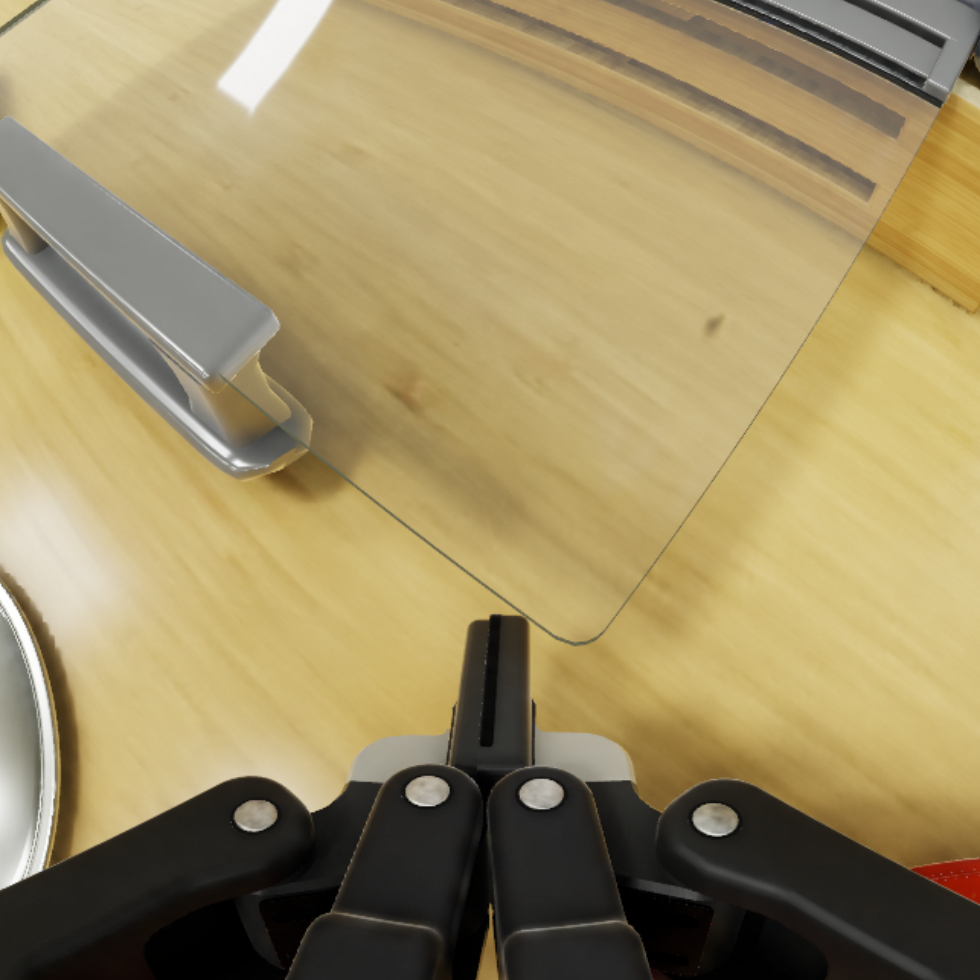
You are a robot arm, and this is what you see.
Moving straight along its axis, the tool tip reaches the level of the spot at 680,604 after 0.04 metres.
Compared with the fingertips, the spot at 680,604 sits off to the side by 0.04 metres to the right.
